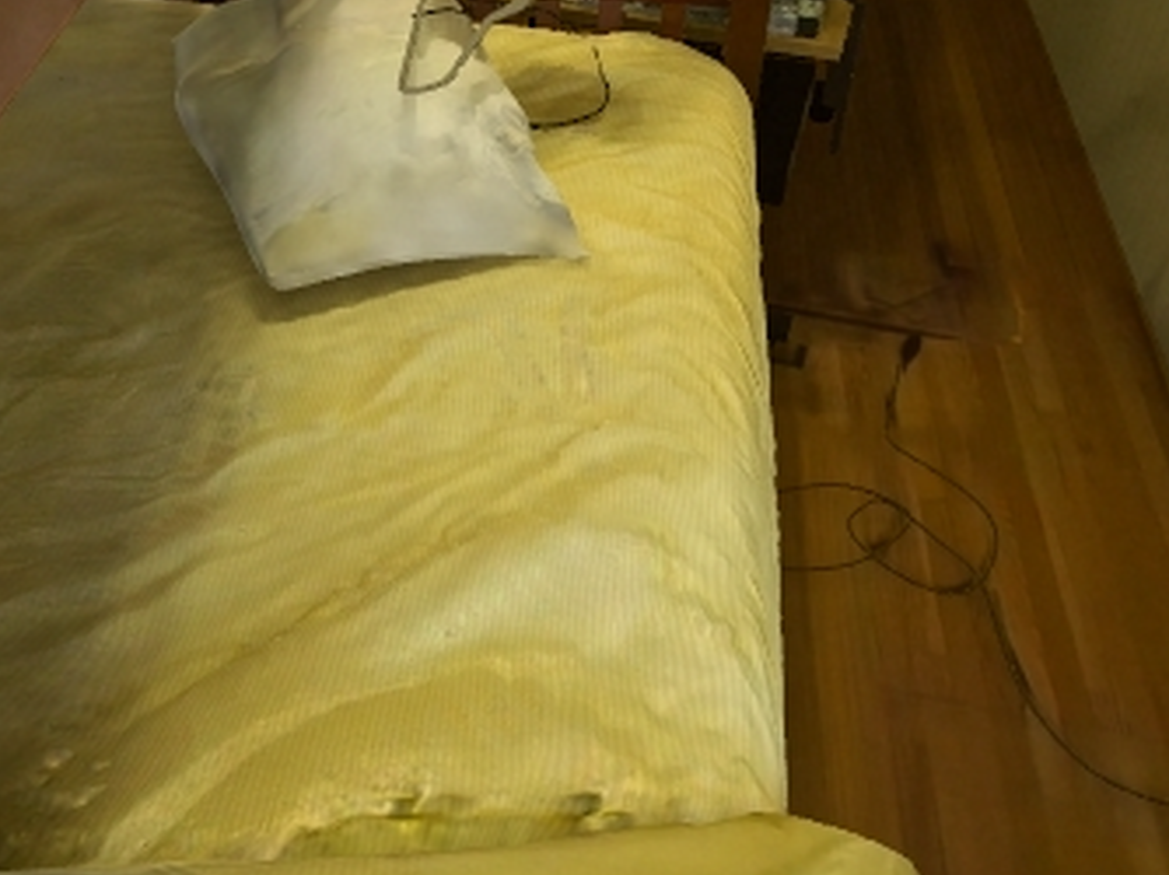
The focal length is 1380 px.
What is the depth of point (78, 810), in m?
1.193
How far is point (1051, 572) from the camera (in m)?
2.518
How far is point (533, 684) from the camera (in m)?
1.272
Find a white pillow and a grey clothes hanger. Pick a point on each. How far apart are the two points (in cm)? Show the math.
White pillow: pixel (463, 183), depth ~ 167.7 cm
Grey clothes hanger: pixel (516, 5), depth ~ 174.9 cm
Difference in the image plane ~ 25.0 cm
Depth difference = 174.9 - 167.7 = 7.2 cm
Distance = sqrt(difference in the image plane**2 + depth difference**2) = sqrt(25.0**2 + 7.2**2) = 26.0 cm
